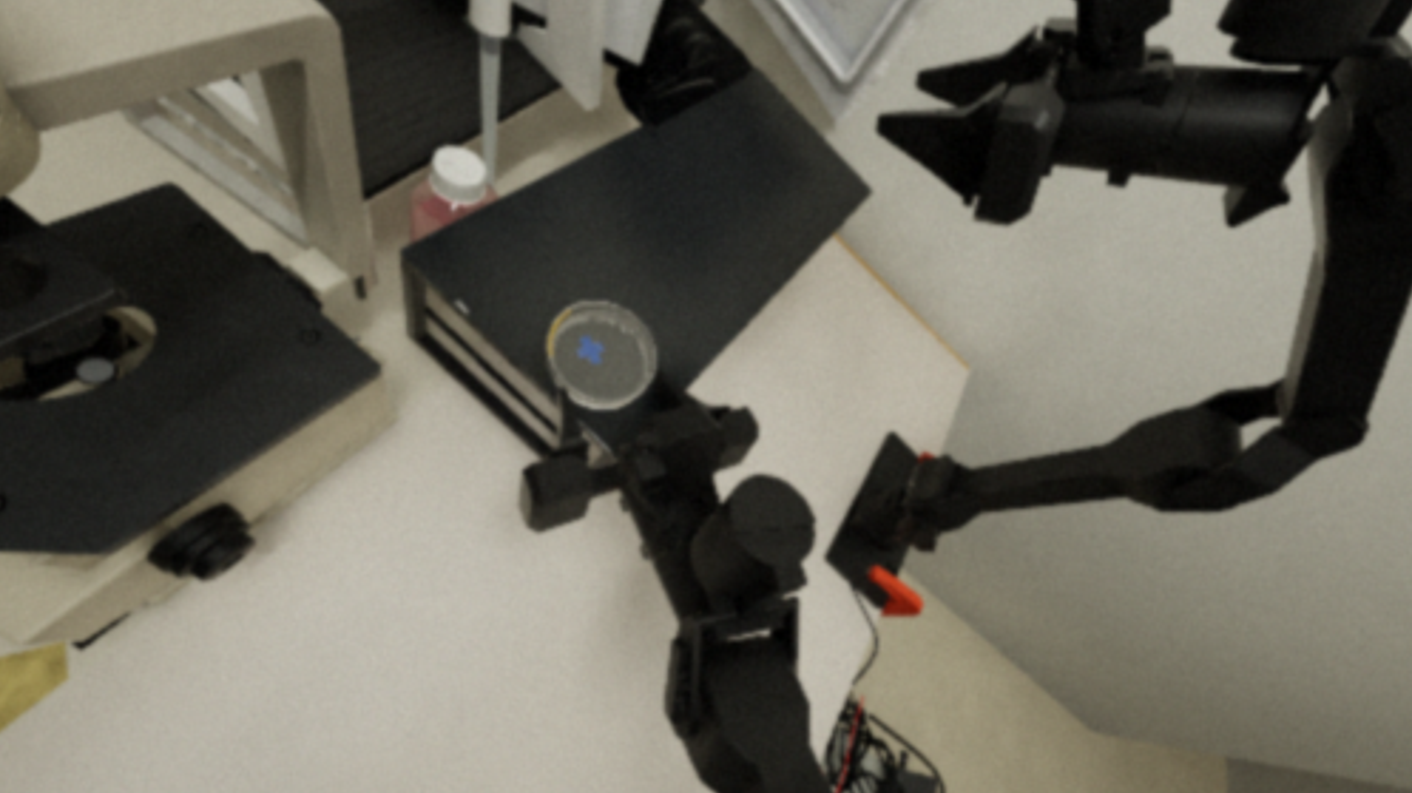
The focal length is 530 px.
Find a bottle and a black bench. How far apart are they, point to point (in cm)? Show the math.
Bottle: pixel (447, 186), depth: about 43.3 cm
Black bench: pixel (757, 163), depth: about 66.4 cm
Offset across the image: about 28.3 cm
Depth offset = 66.4 - 43.3 = 23.1 cm
Distance = sqrt(offset across the image^2 + depth offset^2) = sqrt(28.3^2 + 23.1^2) = 36.5 cm
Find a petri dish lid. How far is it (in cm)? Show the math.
Position in the image: (626, 365)
Edge pixels: (545, 353), (656, 353)
Size in pixels = 656 - 545 = 111 px
Physical size: about 9.2 cm
Distance = focal length * physical size / size in pixels = 530 * 9.2 / 111 = 43.9 cm
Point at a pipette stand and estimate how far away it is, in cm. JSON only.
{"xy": [566, 41], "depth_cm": 51.1}
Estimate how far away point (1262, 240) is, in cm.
66.7
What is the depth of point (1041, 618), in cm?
152.4
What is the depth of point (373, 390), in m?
0.410
